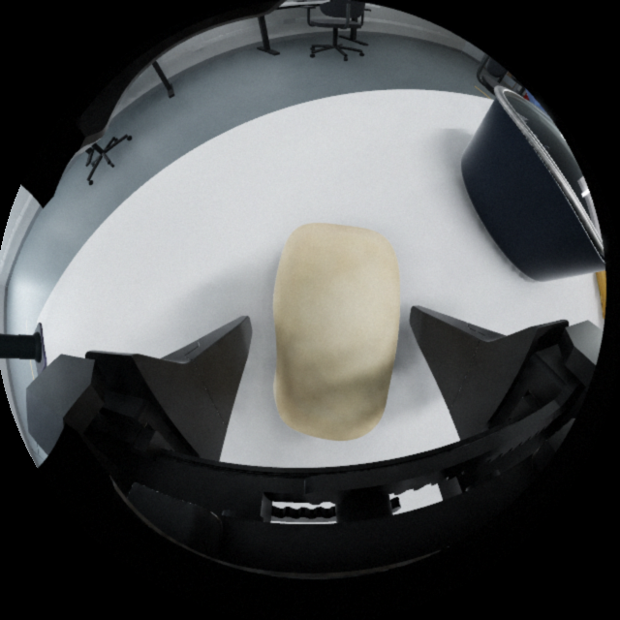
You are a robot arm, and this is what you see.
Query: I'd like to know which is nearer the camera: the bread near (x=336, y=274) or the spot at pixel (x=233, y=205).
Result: The bread near (x=336, y=274)
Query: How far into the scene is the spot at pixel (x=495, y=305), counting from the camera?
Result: 126 millimetres
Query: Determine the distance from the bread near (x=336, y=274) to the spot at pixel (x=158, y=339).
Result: 136 millimetres
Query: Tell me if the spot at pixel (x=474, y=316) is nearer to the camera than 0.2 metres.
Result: Yes
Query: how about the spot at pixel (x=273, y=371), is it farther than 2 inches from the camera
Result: Yes
